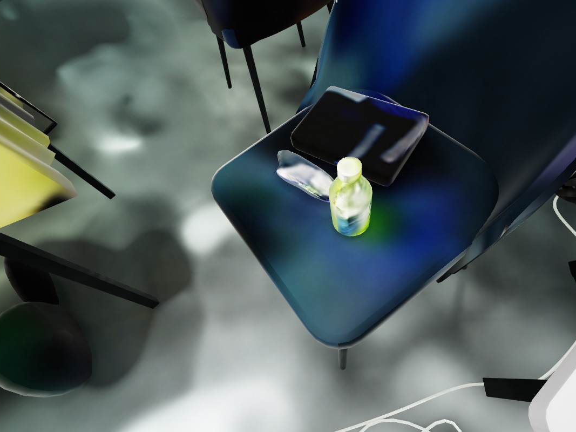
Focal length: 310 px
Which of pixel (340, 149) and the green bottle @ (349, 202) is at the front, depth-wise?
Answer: The green bottle @ (349, 202) sits closer.
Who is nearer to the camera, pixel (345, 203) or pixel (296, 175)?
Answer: I'd say pixel (345, 203).
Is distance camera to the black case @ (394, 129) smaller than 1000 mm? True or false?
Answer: true
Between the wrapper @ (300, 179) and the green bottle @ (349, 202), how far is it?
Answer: Around 149 mm, point to point.
